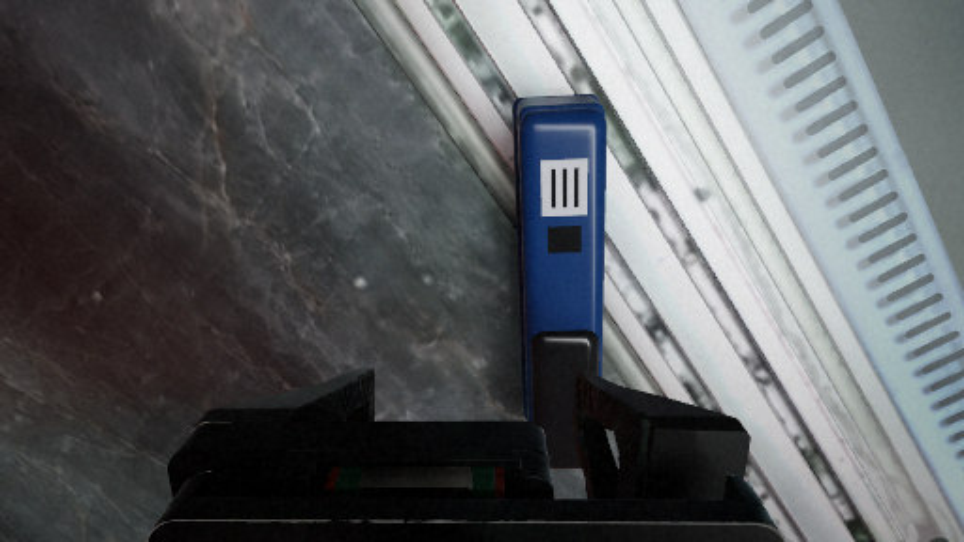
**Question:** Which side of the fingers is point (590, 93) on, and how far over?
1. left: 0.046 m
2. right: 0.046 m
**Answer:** 2

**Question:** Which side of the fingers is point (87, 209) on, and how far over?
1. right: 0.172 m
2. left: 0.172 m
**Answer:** 2

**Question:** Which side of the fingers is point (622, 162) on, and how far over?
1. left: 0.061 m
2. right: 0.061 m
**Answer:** 2

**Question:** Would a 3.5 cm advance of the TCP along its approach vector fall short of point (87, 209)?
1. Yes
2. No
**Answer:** 1

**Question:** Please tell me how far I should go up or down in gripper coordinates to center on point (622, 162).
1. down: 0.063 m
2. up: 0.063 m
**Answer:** 2

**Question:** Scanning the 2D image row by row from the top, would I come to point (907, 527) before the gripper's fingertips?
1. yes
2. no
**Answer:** 2

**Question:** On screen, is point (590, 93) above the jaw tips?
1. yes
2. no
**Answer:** 1

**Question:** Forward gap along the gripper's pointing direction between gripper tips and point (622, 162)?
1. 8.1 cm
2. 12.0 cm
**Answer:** 1

